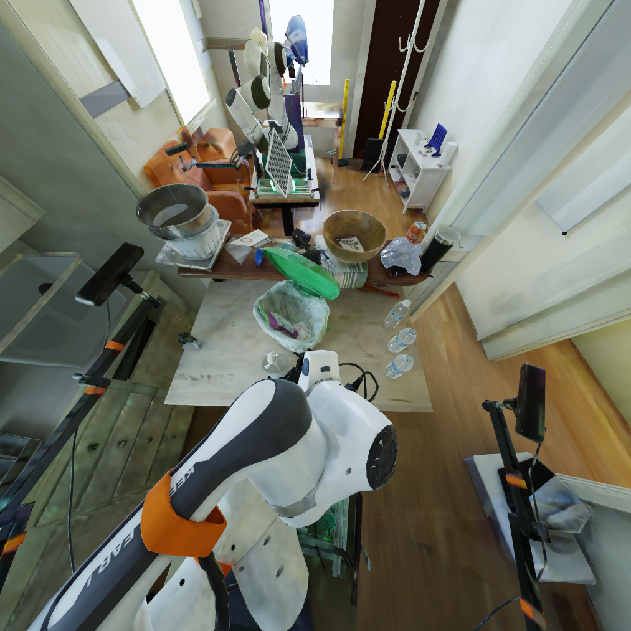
[request] Could you tell me how far apart the steel bowl located at <194, 212> and the large wooden bowl located at <357, 243> really are? Report lengths in cm. Use a full sentence.
[reply] The distance separating the steel bowl located at <194, 212> and the large wooden bowl located at <357, 243> is roughly 76.8 centimeters.
[request] Range to the large wooden bowl located at <357, 243>? Report lengths in cm. Use a full sentence.
[reply] The depth of the large wooden bowl located at <357, 243> is 93.0 centimeters.
[request] In this picture, how far from the camera is the black tumbler located at <427, 265>? Report lengths in cm. Use a full sentence.
[reply] Relative to the camera, the black tumbler located at <427, 265> sits at a depth of 84.8 centimeters.
[request] The steel bowl located at <194, 212> and the kitchen drawer located at <137, 464>: which of them is farther from the lens? Use a full sentence.
[reply] Between the steel bowl located at <194, 212> and the kitchen drawer located at <137, 464>, the one lying at greater depth is the kitchen drawer.
[request] Please give distance of the kitchen drawer located at <137, 464> from the black tumbler located at <427, 265>. Report lengths in cm. Use a full sentence.
[reply] The Euclidean distance from the kitchen drawer located at <137, 464> to the black tumbler located at <427, 265> measures 178.9 centimeters.
[request] Calculate the distance from the spot at <131, 218> to the spot at <539, 157>. Report lengths in cm. Use a full sentence.
[reply] The direct distance between the spot at <131, 218> and the spot at <539, 157> works out to 145.6 centimeters.
[request] Looking at this photo, is the spot at <475, 461> farther from the camera than the spot at <57, 127>?
[reply] yep
